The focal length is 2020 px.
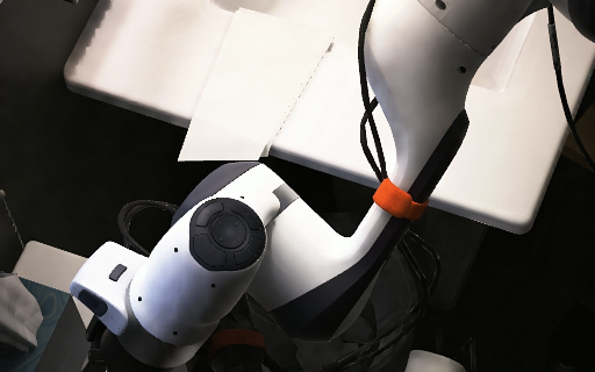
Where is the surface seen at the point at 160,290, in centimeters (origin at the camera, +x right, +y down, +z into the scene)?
(-12.0, 9.1, 176.9)

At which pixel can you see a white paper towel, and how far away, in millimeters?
[269, 57], 2242 millimeters

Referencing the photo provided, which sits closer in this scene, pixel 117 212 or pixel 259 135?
pixel 259 135

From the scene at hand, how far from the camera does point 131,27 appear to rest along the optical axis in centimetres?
228.5

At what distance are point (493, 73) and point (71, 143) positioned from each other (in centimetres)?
50.1

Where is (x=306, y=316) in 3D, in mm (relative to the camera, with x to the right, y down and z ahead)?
(8, 117, 1806)

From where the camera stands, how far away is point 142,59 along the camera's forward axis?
2.26 m

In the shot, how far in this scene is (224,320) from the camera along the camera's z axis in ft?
6.22

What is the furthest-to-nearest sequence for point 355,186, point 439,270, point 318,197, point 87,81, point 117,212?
1. point 318,197
2. point 355,186
3. point 117,212
4. point 87,81
5. point 439,270

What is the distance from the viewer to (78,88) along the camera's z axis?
2.27 meters

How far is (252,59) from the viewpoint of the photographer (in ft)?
7.36

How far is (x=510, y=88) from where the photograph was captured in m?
2.21

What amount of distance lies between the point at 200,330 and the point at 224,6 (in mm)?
623

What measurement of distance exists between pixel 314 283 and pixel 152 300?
0.14m

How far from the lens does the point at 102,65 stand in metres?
2.26

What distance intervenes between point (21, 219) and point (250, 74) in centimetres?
31.3

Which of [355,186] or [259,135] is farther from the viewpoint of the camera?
[355,186]

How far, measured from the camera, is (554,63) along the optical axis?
1.98m
